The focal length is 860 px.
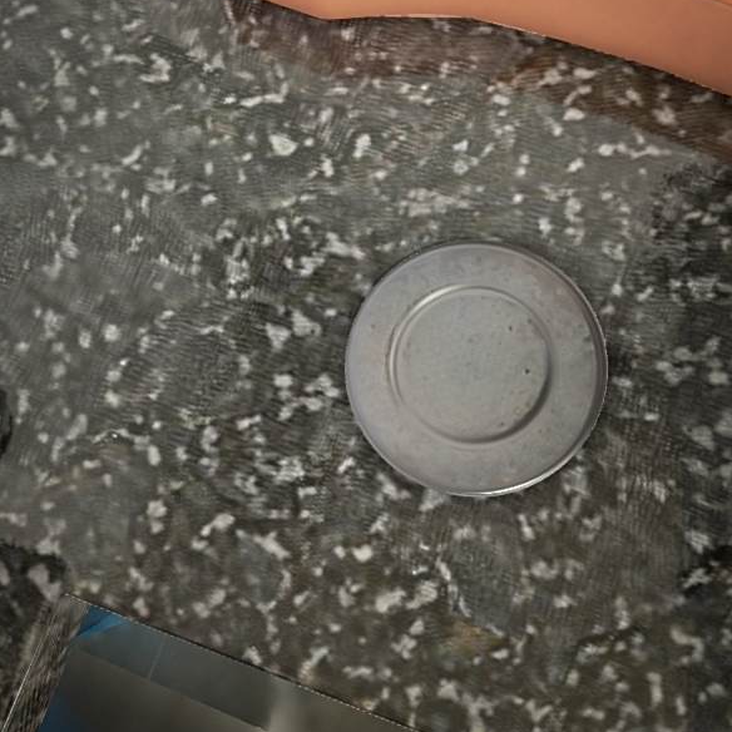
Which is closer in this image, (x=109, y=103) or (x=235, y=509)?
(x=235, y=509)

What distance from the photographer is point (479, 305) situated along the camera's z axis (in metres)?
0.334

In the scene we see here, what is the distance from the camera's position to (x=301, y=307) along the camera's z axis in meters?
0.344

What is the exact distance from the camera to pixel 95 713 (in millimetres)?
939

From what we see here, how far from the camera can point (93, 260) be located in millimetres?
357

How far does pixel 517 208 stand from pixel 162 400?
16.1 centimetres

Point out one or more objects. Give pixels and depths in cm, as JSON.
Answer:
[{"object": "medium grey burner cap", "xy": [473, 342], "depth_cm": 33.2}]

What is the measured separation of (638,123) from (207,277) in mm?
184

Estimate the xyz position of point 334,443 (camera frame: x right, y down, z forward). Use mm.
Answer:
(-12, 30, 334)

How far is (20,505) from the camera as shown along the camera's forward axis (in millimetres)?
342

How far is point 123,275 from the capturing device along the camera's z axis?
13.95 inches

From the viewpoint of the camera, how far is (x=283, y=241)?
0.350 m

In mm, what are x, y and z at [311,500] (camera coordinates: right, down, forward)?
(-21, 52, 331)

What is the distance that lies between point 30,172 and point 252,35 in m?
0.111

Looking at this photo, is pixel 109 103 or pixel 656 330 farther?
pixel 109 103

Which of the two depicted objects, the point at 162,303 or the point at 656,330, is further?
the point at 162,303

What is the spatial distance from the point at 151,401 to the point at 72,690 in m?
0.771

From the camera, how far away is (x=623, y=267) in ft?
1.097
